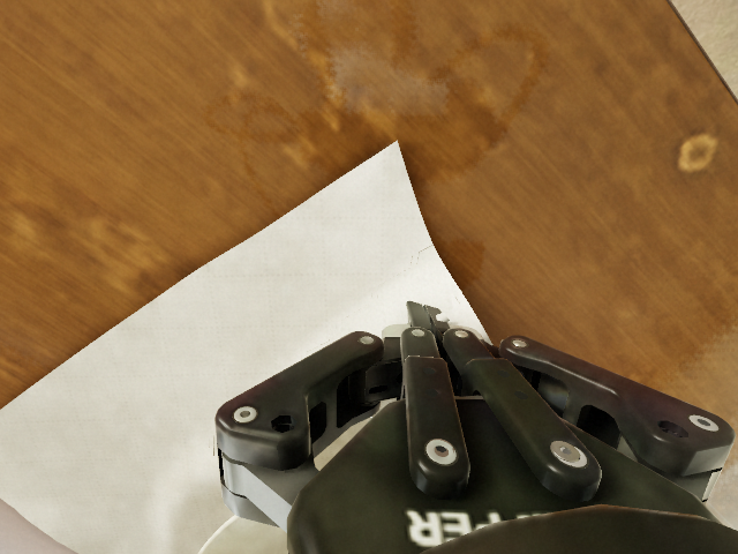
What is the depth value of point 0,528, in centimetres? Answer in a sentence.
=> Point 0,528 sits 21.4 centimetres from the camera.
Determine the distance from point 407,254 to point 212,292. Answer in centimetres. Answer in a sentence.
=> The direct distance between point 407,254 and point 212,292 works out to 9.0 centimetres.
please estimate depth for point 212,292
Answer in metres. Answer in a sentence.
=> Relative to the camera, point 212,292 sits at a depth of 0.167 metres.
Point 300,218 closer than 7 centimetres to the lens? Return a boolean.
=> false
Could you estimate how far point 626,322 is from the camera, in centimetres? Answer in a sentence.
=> Relative to the camera, point 626,322 sits at a depth of 18.6 centimetres.
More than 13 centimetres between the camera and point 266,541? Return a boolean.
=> true
